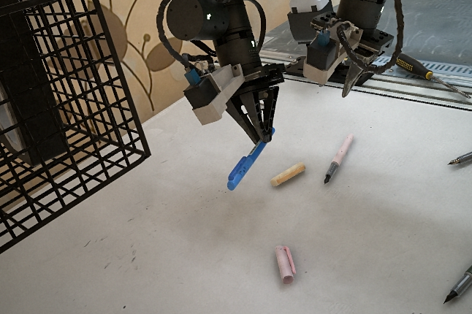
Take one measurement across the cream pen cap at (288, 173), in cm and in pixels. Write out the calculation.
True span ~ 5.7 cm
Opposite edges: (271, 183), (304, 165)
Apparent span = sqrt((304 - 271)**2 + (183 - 165)**2) = 38 px
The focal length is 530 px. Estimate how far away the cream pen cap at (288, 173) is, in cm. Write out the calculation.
Depth = focal length * true span / apparent span = 530 * 5.7 / 38 = 79.5 cm
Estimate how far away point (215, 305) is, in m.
0.60
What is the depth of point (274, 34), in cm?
131.2
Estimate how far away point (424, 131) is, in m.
0.81
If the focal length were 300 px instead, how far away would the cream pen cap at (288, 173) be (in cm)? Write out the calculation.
Depth = focal length * true span / apparent span = 300 * 5.7 / 38 = 45.0 cm
